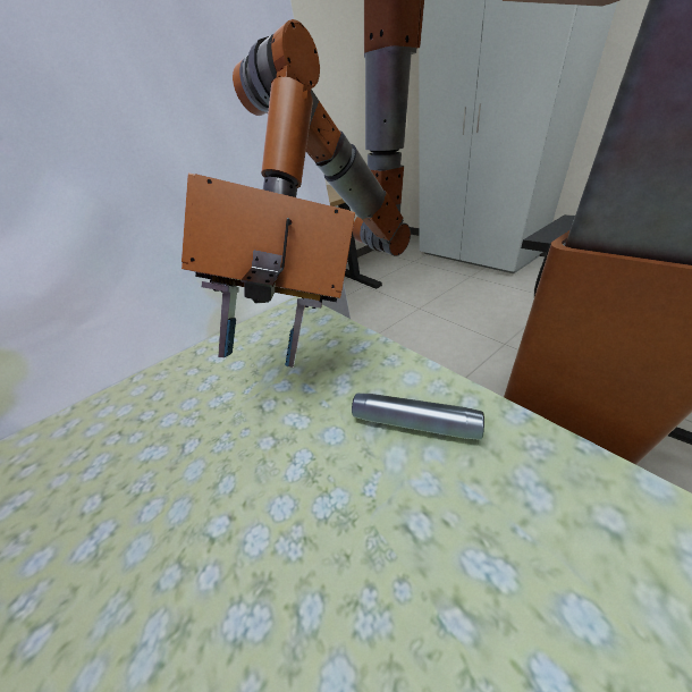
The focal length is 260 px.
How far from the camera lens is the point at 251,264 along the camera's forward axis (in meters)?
0.259

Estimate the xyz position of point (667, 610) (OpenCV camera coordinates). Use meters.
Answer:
(0.208, 0.171, 0.166)

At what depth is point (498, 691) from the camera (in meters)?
0.155

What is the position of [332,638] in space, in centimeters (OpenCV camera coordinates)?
(-0.9, 20.6, 18.4)

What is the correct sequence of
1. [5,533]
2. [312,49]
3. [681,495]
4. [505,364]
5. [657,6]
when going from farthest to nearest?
1. [505,364]
2. [5,533]
3. [312,49]
4. [681,495]
5. [657,6]

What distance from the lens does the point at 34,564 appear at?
10.19 inches

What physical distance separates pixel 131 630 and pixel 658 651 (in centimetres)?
36.4

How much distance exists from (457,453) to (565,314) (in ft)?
0.563

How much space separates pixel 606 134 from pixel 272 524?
1.358 ft

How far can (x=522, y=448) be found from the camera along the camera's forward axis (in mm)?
260

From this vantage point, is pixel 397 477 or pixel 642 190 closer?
pixel 642 190

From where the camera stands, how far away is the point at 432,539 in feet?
0.712

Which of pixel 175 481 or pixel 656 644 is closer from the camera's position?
pixel 656 644

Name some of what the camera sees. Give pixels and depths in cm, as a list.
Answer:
- silver steel pipe [437, 421]: 27.0 cm

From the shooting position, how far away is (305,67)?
0.250m

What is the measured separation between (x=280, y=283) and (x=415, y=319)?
1567 mm

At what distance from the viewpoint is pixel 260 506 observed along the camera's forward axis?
0.263 metres

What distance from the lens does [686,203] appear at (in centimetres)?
16.6
